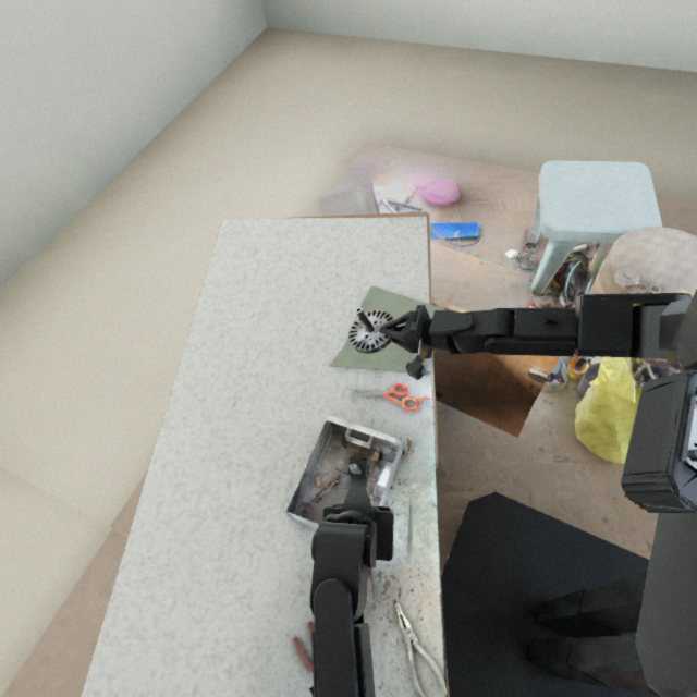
whats closer to the camera the steel pliers at 410,634 or the pink rounded block at 436,191 steel pliers
Determine the additional camera distance of the surface at 547,265 over the grey slotted disc at 364,331. Give it in meters. Roughly is fine. Just the number. 0.9
Has the pale blue-green stool at 570,191 got more than 0.9 meters of space between it and the camera? True or false? True
For this image, determine the depth of the scissors at 373,393. Give it in meters. Roughly is fine. Just the number. 1.1
What distance separates the steel pliers at 410,634 from the scissors at 373,393 (meters)? Roughly is fine. Just the number. 0.5
In this picture, how far from the camera is the surface at 637,380 (meters)? Roughly is fine. Just the number. 1.3
What's the spatial distance between the surface at 637,380 and the pale blue-green stool at 570,191 (meters)? Roughly is fine. Just the number. 0.9
